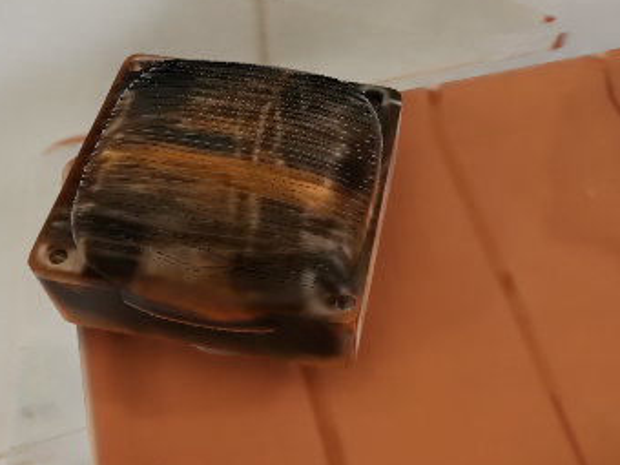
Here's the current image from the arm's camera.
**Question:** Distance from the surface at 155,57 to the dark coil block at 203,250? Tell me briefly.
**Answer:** That's roughly 3.0 in.

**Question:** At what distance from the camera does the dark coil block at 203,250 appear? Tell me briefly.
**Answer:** 6.6 in or so.

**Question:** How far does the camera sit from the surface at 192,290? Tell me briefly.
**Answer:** 6.5 in, roughly.

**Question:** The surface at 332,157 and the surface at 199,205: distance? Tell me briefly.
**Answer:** approx 1.3 in

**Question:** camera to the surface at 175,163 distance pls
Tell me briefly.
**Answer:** Approximately 7.0 in.

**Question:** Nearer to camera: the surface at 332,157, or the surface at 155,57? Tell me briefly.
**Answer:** That's the surface at 332,157.

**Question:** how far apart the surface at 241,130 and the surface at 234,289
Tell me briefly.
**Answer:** Around 1.6 in, point to point.

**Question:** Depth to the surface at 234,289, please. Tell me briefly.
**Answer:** About 6.5 in from the camera.

